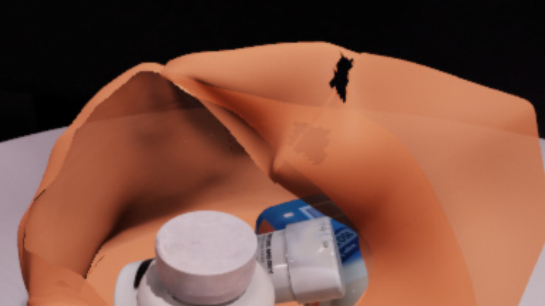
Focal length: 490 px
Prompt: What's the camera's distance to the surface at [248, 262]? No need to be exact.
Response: 17 centimeters.

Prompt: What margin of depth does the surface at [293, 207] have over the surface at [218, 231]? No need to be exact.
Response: 12 centimeters.

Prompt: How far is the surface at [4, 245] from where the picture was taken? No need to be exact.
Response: 31 centimeters.

